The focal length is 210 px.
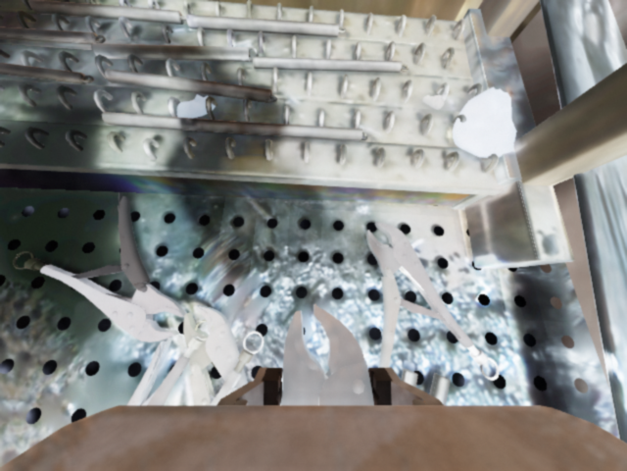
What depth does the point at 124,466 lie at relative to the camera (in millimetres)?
61

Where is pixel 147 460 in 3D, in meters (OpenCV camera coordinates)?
(-0.051, 0.068, 0.063)

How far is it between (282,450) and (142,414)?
5.8 centimetres

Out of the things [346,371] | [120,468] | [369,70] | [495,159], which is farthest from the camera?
[369,70]

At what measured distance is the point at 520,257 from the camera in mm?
231

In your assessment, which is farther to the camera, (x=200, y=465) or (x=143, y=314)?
(x=143, y=314)

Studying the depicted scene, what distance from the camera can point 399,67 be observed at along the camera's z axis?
0.28 metres

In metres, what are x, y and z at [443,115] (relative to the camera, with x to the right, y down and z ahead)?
(0.175, -0.162, 0.277)

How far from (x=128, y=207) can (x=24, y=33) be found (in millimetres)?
249

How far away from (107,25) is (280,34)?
244 mm

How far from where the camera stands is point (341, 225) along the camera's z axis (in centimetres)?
37.3

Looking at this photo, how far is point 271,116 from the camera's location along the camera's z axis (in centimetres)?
26.6

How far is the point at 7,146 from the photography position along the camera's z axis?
24.0cm

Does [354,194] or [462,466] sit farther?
[354,194]

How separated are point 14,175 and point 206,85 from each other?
28.8 cm

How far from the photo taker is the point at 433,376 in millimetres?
262

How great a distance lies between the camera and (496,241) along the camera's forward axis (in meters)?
0.26
